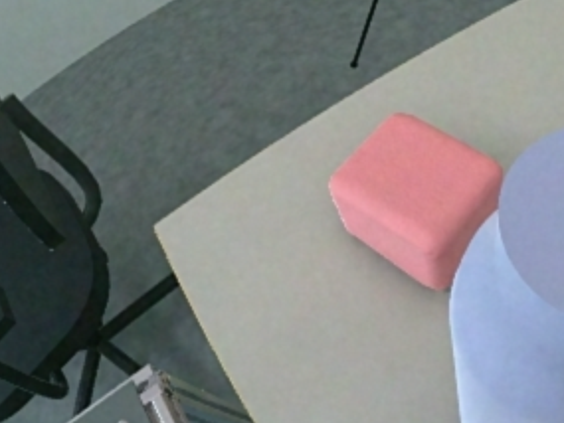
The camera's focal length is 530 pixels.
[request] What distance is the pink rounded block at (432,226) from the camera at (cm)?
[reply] That's 31.9 cm.
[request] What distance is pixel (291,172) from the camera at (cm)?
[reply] That's 47.5 cm.
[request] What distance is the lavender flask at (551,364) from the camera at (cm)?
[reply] That's 10.6 cm.
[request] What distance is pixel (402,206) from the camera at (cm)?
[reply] That's 33.3 cm.
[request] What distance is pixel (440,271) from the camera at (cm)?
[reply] That's 34.0 cm.
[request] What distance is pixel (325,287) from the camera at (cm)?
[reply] That's 40.8 cm.
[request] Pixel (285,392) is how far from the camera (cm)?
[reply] It's 37.5 cm away.
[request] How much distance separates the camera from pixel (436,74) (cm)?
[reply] I'd estimate 48.4 cm.
